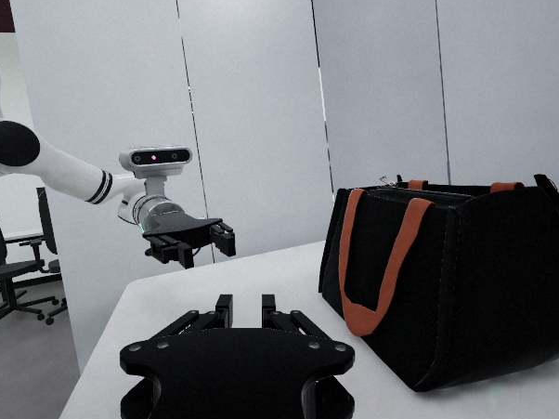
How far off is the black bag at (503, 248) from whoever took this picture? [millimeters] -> It's about 269 millimetres away.
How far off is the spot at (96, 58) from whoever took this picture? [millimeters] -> It's about 714 millimetres away.
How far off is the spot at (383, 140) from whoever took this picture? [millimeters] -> It's about 678 millimetres away.
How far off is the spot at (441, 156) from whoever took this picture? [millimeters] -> It's about 553 millimetres away.
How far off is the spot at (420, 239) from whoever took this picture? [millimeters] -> It's about 292 millimetres away.
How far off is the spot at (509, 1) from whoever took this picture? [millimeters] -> It's about 419 millimetres away.
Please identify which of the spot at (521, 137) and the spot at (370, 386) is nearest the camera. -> The spot at (370, 386) is closer.
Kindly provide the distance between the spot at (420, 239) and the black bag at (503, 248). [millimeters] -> 66 millimetres or so.
